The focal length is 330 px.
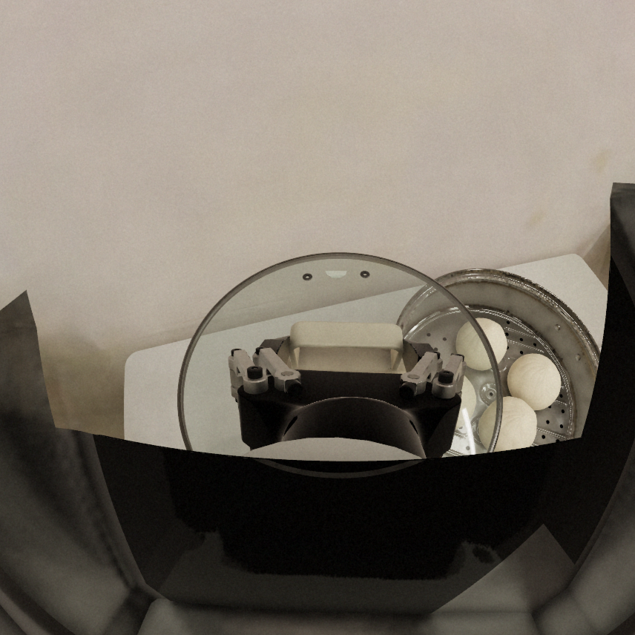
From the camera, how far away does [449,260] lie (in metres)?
0.664

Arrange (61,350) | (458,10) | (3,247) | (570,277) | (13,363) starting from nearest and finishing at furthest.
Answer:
(13,363)
(458,10)
(3,247)
(61,350)
(570,277)

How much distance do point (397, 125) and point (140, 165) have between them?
34.6 centimetres

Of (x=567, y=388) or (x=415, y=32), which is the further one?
(x=567, y=388)

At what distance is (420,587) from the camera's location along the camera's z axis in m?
0.017

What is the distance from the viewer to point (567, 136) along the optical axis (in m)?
0.434

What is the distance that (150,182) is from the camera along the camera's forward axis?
1.218ft

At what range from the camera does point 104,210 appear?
377mm

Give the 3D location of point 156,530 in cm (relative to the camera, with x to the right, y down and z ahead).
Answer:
(-1.1, 1.5, 1.8)

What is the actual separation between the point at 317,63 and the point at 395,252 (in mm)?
380

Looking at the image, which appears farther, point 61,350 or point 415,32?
point 61,350

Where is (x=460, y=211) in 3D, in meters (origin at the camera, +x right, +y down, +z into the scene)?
(0.266, -0.199, 0.553)

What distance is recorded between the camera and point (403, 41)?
290 mm

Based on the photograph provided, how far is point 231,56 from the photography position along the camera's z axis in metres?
0.273

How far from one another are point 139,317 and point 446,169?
1.995 ft

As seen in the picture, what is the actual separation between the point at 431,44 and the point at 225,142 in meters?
0.292

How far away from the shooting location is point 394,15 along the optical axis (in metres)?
0.260

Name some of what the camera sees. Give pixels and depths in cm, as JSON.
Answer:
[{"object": "white steamed baozi", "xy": [529, 381], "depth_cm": 33.7}]
